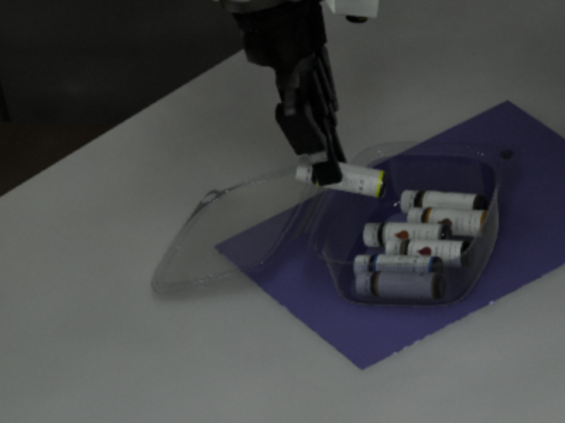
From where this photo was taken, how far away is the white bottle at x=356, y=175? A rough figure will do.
10 ft
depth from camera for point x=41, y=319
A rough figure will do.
10 ft
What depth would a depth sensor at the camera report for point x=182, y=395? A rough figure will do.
10 ft
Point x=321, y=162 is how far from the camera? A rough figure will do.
10 ft
